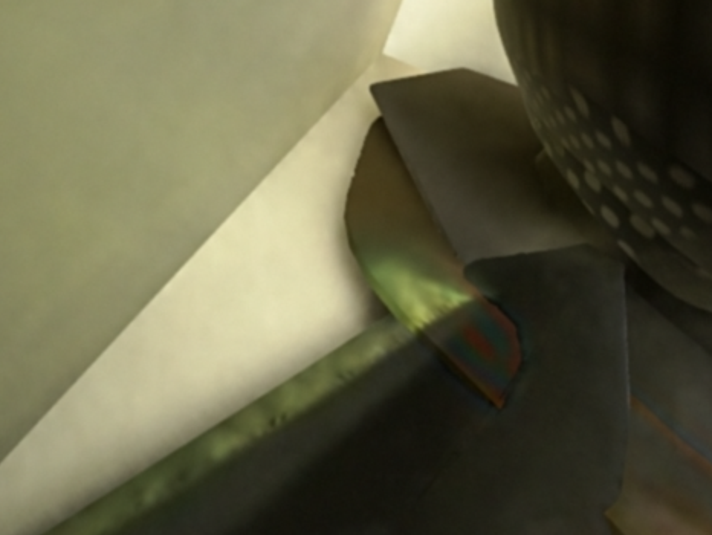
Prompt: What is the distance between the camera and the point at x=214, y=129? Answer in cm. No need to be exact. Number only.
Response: 6

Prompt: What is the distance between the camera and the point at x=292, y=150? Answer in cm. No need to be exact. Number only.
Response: 12

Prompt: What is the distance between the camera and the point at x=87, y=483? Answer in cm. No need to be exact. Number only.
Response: 5

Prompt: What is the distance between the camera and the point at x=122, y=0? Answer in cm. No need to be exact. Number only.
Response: 3

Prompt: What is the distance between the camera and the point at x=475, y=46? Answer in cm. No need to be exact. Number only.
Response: 24

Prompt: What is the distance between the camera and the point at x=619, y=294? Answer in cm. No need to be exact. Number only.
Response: 9

